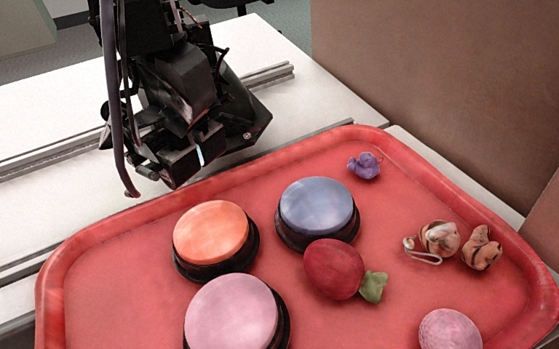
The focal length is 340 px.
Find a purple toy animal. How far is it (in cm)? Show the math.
Position in the image: (360, 167)
Endpoints: (349, 159), (379, 169)
Size in pixels = √((379 − 349)² + (169 − 159)²) = 32 px
Actual size ≈ 3.6 cm
Depth = focal length × actual size ÷ size in pixels = 340 × 3.6 ÷ 32 = 38.2 cm
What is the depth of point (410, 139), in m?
0.46
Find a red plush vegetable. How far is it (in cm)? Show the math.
Position in the image: (345, 267)
Endpoints: (304, 253), (382, 292)
Size in pixels = √((382 − 304)² + (292 − 253)²) = 87 px
Actual size ≈ 7.1 cm
Depth = focal length × actual size ÷ size in pixels = 340 × 7.1 ÷ 87 = 27.7 cm
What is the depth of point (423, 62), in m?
0.42
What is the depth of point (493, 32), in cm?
32.6
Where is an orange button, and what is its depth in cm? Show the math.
Position in the image: (220, 227)
Endpoints: (171, 254), (257, 227)
Size in pixels = √((257 − 171)² + (254 − 227)²) = 90 px
Actual size ≈ 8.8 cm
Depth = focal length × actual size ÷ size in pixels = 340 × 8.8 ÷ 90 = 33.2 cm
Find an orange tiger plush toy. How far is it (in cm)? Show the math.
Position in the image: (442, 244)
Endpoints: (412, 257), (456, 228)
Size in pixels = √((456 − 412)² + (257 − 228)²) = 53 px
Actual size ≈ 4.6 cm
Depth = focal length × actual size ÷ size in pixels = 340 × 4.6 ÷ 53 = 29.5 cm
